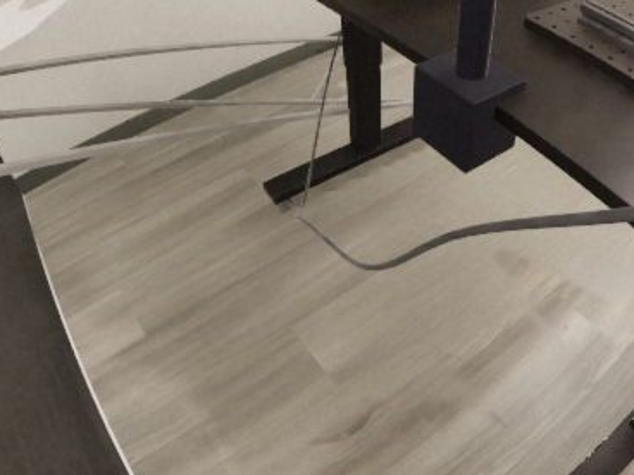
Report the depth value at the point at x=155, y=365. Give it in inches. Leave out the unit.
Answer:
43.8
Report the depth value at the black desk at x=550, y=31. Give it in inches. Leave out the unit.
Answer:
18.9
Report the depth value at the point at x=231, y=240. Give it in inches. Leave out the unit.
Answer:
52.5
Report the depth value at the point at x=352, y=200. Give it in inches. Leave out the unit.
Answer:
54.7
